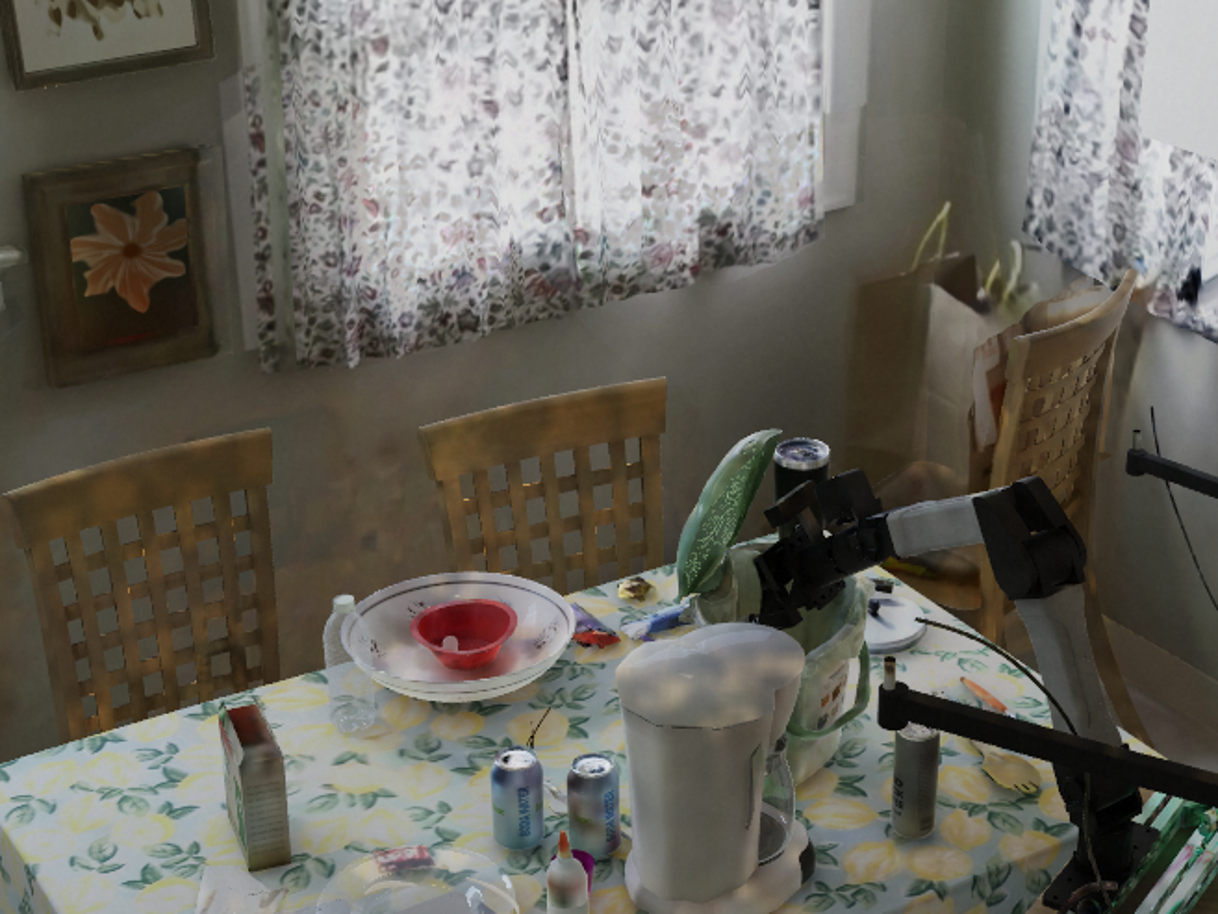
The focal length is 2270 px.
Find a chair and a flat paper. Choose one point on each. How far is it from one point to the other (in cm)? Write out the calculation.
Chair: at (631, 419), depth ≈ 366.1 cm
Flat paper: at (219, 911), depth ≈ 273.4 cm
Offset in the image plane ≈ 78.8 cm
Depth offset = 366.1 − 273.4 = 92.7 cm
Distance = √(offset in the image plane² + depth offset²) = √(78.8² + 92.7²) = 121.7 cm
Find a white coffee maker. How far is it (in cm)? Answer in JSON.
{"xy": [744, 694], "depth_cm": 259.2}
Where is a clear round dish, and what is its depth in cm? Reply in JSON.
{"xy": [458, 885], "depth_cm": 277.6}
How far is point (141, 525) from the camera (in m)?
3.45
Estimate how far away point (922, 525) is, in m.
2.70
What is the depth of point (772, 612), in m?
2.90
